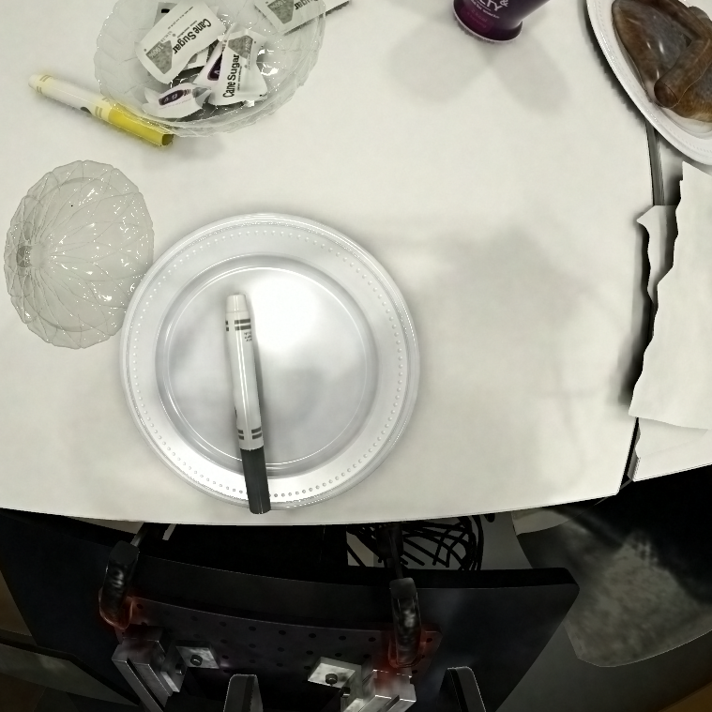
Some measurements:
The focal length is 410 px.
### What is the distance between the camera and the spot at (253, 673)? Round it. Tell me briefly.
It's about 0.29 meters away.

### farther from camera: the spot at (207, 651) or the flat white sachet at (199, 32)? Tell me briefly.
The farther one is the spot at (207, 651).

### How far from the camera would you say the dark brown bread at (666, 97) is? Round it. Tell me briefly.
It's about 0.20 meters away.

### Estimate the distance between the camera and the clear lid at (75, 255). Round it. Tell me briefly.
0.20 meters.

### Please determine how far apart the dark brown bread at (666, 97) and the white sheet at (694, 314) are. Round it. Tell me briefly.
Roughly 0.17 meters in a straight line.

